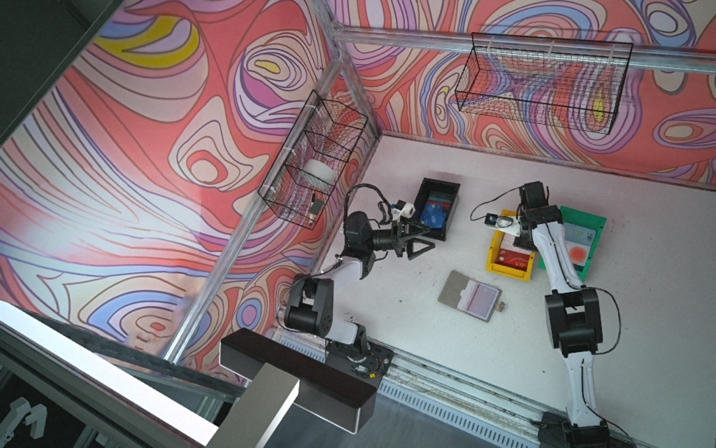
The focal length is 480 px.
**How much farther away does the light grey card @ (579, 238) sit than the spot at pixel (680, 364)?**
0.20 meters

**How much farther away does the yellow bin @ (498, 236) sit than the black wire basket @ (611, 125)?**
0.32 meters

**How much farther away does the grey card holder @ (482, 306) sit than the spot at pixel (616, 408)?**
0.19 meters

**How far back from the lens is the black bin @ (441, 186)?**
1.50 meters

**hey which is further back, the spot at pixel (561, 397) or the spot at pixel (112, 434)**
the spot at pixel (561, 397)

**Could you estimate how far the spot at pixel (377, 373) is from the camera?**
1.34 meters

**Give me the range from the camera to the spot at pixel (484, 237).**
1.44 meters

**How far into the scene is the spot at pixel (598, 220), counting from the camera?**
1.29 meters

